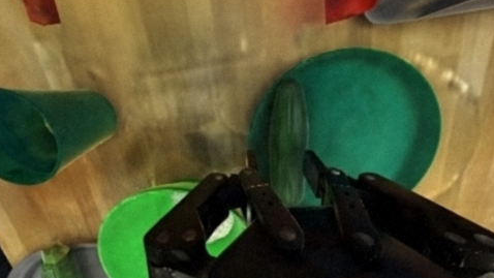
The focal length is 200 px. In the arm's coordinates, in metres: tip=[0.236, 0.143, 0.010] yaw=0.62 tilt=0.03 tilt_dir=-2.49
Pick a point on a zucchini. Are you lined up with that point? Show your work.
Zucchini: pixel (54, 264)
Where the gripper would land: (275, 150)
Gap right in the image: about -0.265 m
Gap up in the image: about -0.150 m
Image right, in the arm's axes = (cos(yaw), sin(yaw)) = (cos(0.62), sin(0.62)) = (0.814, 0.581)
Image up, in the arm's axes = (-sin(yaw), cos(yaw)) = (-0.581, 0.814)
Move = gap right * image right + gap up * image up = -0.265 * (0.814, 0.581) + (-0.150) * (-0.581, 0.814) = (-0.129, -0.276) m
Target = tip + move = (0.236, 0.143) + (-0.129, -0.276) = (0.107, -0.133) m
Distance to move = sqrt((-0.129)^2 + (-0.276)^2) = 0.305 m
Lined up (within 0.02 m)? 0.305 >= 0.02, so no
